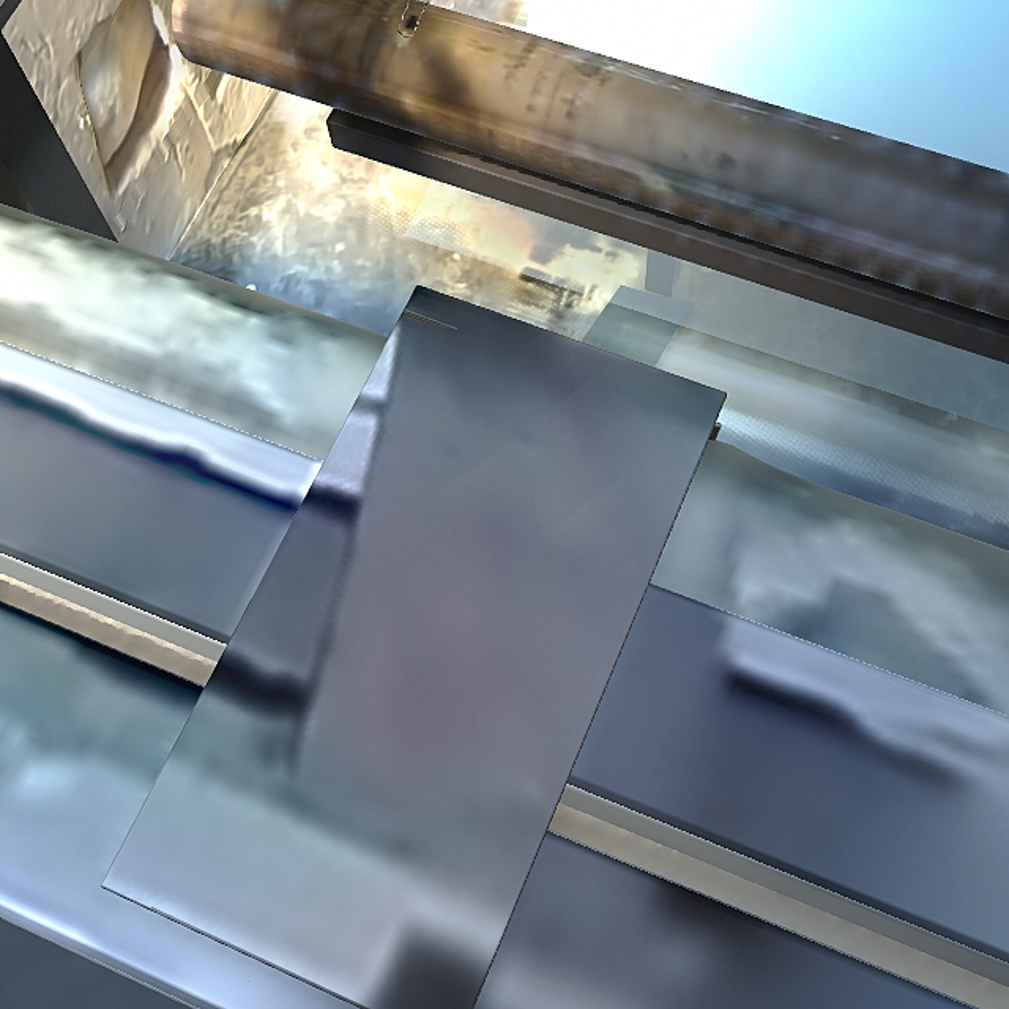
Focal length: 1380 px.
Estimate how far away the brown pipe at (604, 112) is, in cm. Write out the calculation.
True size: about 7.5 cm
Endpoints: (582, 185), (621, 60)
Size in the image = sqrt((621 - 582)^2 + (185 - 60)^2) = 131 px
Distance = focal length * true size / size in the image = 1380 * 7.5 / 131 = 79.0 cm
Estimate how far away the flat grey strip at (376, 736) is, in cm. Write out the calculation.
True size: about 19.5 cm
Endpoints: (277, 969), (549, 331)
Size in the image = sqrt((549 - 277)^2 + (969 - 331)^2) = 694 px
Distance = focal length * true size / size in the image = 1380 * 19.5 / 694 = 38.8 cm
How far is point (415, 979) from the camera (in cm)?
34.5
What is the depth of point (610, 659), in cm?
37.5
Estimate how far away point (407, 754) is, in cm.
36.7
